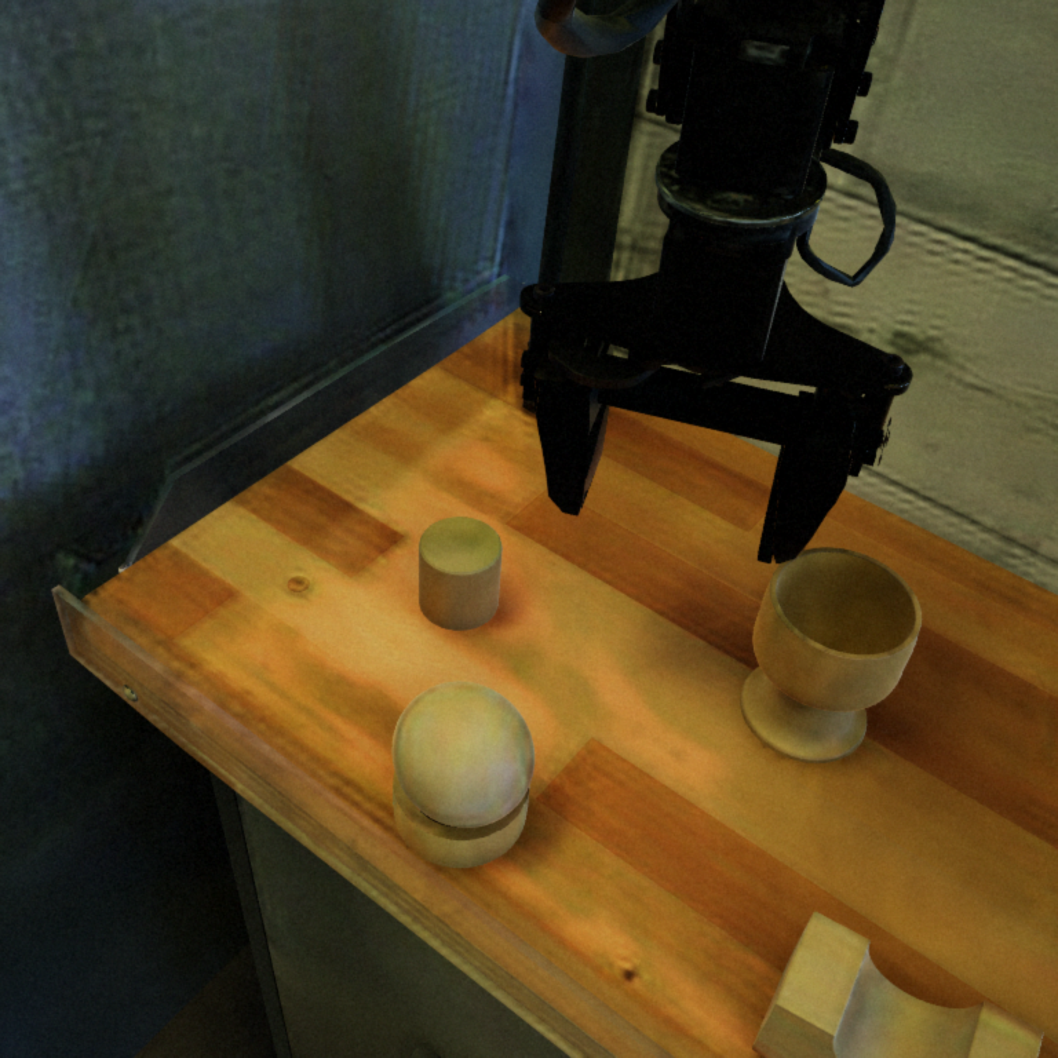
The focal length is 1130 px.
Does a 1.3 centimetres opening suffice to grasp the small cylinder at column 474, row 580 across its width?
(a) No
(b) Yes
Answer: (a) No
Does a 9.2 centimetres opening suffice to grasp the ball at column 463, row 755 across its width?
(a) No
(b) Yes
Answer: (b) Yes
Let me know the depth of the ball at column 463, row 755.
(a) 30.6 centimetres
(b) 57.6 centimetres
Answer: (a) 30.6 centimetres
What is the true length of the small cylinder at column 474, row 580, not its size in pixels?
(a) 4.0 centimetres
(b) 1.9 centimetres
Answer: (a) 4.0 centimetres
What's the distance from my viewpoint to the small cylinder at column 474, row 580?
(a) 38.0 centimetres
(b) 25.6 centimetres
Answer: (a) 38.0 centimetres
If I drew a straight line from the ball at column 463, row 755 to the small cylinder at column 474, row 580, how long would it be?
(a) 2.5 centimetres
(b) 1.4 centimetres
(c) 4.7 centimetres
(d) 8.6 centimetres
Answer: (d) 8.6 centimetres
